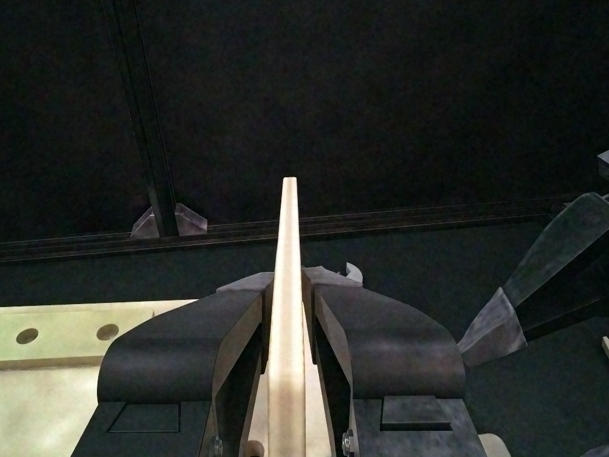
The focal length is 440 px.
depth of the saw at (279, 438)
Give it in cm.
7.8 cm

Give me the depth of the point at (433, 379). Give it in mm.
77 mm

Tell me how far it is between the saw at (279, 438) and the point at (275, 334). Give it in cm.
1.9 cm

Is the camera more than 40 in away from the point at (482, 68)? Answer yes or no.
no

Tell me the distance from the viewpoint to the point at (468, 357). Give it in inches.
6.8 in

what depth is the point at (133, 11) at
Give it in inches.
12.8 in

